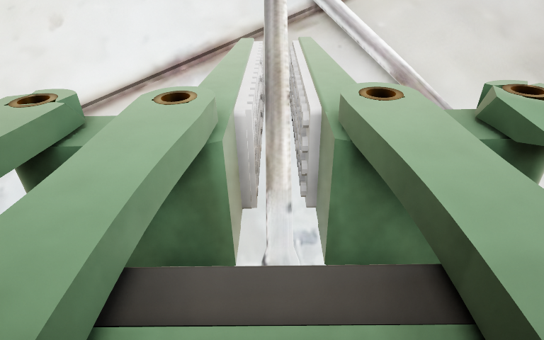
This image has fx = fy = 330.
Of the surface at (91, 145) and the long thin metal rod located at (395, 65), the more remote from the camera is the long thin metal rod located at (395, 65).
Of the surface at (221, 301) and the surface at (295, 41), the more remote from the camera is the surface at (295, 41).
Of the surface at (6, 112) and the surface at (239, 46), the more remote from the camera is the surface at (239, 46).
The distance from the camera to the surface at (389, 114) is 3.9cm.
